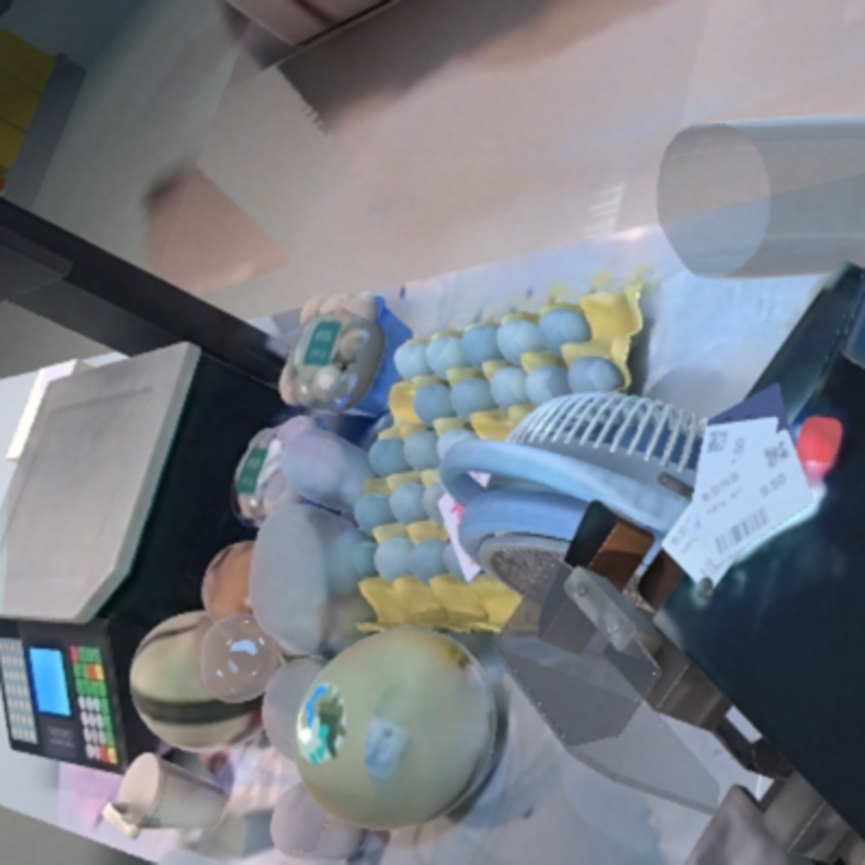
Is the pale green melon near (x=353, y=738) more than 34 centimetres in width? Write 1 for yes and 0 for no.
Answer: 0
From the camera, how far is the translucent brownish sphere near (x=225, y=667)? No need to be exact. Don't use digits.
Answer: one hundred eight centimetres
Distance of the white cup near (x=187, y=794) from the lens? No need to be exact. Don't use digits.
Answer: one hundred nineteen centimetres
